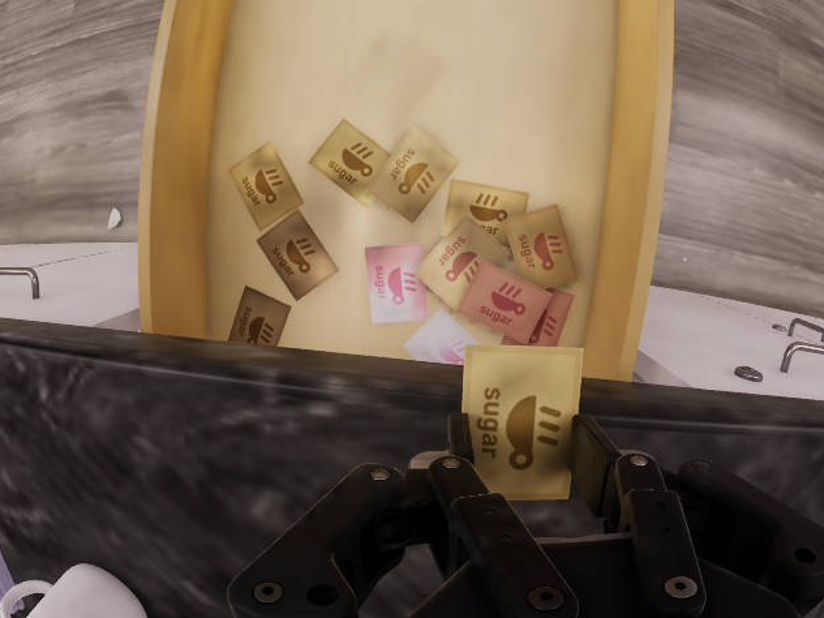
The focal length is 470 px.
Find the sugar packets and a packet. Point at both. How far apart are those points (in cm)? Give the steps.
Sugar packets: pixel (539, 243), depth ≈ 32.8 cm
Packet: pixel (510, 201), depth ≈ 32.4 cm
Difference in the image plane ≈ 3.7 cm
Depth difference = 32.8 − 32.4 = 0.4 cm
Total distance = √(difference in the image plane² + depth difference²) = √(3.7² + 0.4²) = 3.7 cm
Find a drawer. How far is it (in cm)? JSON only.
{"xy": [532, 82], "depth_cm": 29.9}
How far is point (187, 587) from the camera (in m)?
0.250
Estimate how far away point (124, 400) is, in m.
0.210
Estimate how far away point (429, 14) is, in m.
0.284
